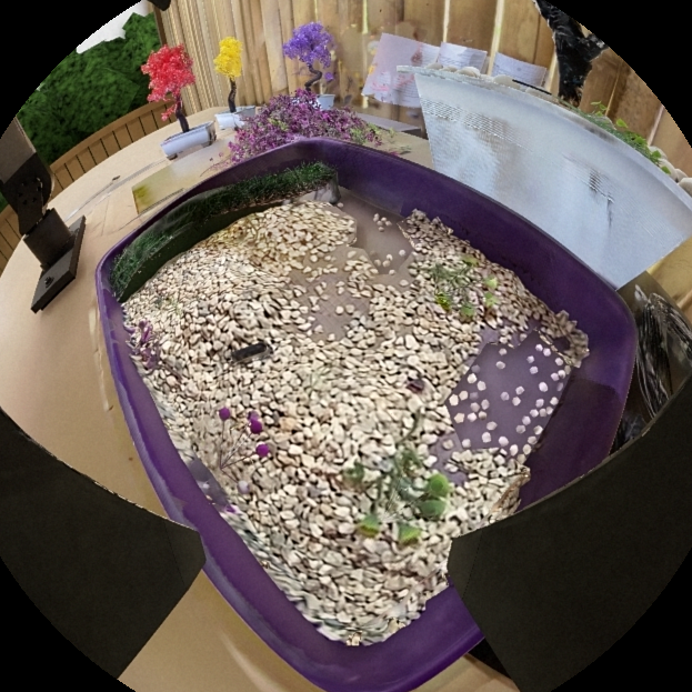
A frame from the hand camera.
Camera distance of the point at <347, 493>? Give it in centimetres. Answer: 9.2
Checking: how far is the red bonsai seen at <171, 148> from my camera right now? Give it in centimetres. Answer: 34.9
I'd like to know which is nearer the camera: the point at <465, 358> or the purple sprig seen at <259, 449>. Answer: purple sprig seen at <259, 449>
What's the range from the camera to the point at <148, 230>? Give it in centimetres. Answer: 15.3
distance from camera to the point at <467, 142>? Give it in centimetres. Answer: 15.8
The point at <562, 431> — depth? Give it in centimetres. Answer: 9.6
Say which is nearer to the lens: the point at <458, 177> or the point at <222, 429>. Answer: point at <222, 429>
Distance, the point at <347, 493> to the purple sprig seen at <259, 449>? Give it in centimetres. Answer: 3.9
